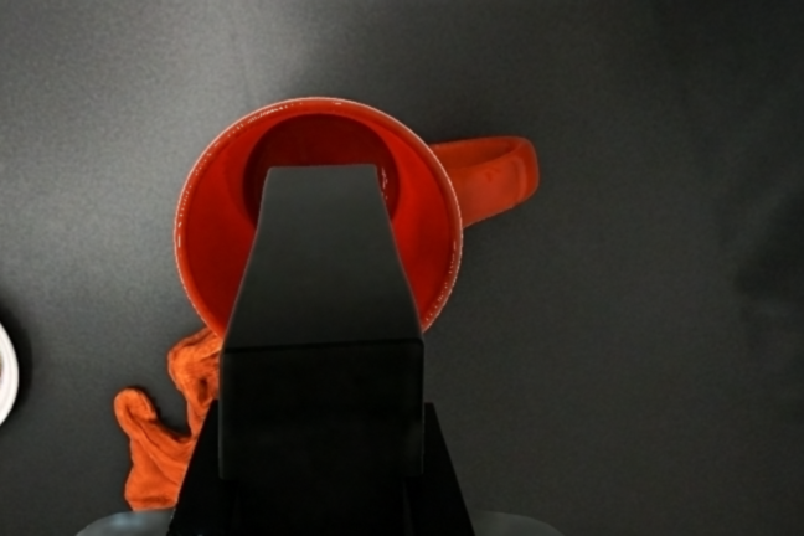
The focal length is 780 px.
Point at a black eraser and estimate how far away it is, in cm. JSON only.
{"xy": [281, 356], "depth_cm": 9.2}
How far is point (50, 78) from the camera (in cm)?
33.7
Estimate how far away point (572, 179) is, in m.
0.349
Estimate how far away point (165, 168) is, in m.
0.347
